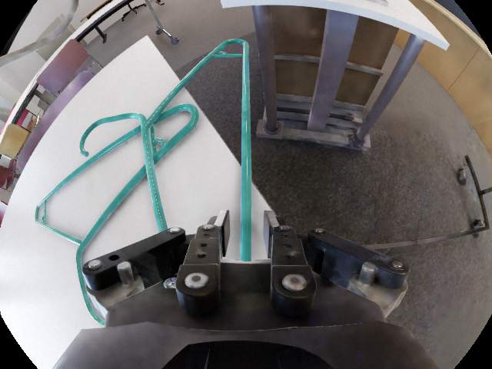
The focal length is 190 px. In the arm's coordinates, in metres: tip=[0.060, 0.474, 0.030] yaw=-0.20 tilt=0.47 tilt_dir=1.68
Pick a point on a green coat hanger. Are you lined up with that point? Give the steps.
Green coat hanger: pixel (246, 123)
Where the gripper would land: (246, 222)
Error right in the image: about -0.002 m
Error up in the image: about 0.100 m
Image right, in the arm's axes = (cos(yaw), sin(yaw)) = (cos(-0.20), sin(-0.20)) = (0.980, -0.199)
Image up, in the arm's axes = (-sin(yaw), cos(yaw)) = (0.199, 0.980)
Move = error right * image right + error up * image up = -0.002 * (0.980, -0.199) + 0.100 * (0.199, 0.980) = (0.018, 0.098) m
Goal = tip + move = (0.060, 0.474) + (0.018, 0.098) = (0.078, 0.572) m
Length of the move = sqrt(0.018^2 + 0.098^2) = 0.100 m
Lined up (within 0.02 m)? 0.100 >= 0.02, so no
